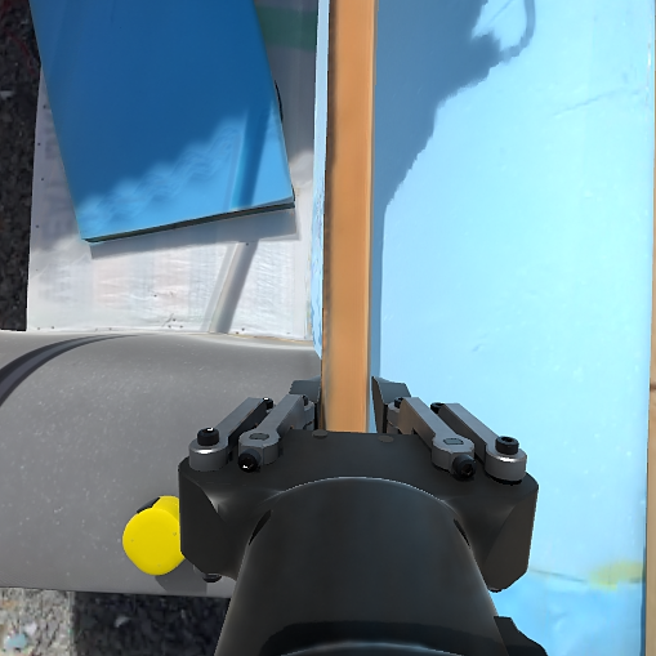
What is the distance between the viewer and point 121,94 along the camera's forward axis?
79.1 centimetres

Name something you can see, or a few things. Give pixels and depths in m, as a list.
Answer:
- wooden plank (351,155): 0.203 m

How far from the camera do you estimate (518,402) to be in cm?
28.7

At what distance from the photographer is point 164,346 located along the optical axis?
0.579 meters

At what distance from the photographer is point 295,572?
0.221 ft

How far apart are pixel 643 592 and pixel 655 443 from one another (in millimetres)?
93

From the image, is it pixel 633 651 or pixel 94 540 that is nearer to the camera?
pixel 633 651

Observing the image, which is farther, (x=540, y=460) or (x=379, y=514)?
(x=540, y=460)

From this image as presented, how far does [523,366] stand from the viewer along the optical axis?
0.939ft

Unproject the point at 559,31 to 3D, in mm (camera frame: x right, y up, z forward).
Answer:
(143, 183, 280)

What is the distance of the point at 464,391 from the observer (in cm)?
30.2

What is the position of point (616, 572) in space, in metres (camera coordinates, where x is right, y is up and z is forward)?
(0.174, -0.148, 0.273)

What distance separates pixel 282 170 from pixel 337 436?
0.715 m

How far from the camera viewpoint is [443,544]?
0.077 meters

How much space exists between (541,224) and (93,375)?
1.540ft

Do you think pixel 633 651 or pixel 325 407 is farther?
pixel 633 651

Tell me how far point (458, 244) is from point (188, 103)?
659mm

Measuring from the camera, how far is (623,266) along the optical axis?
27.1 centimetres
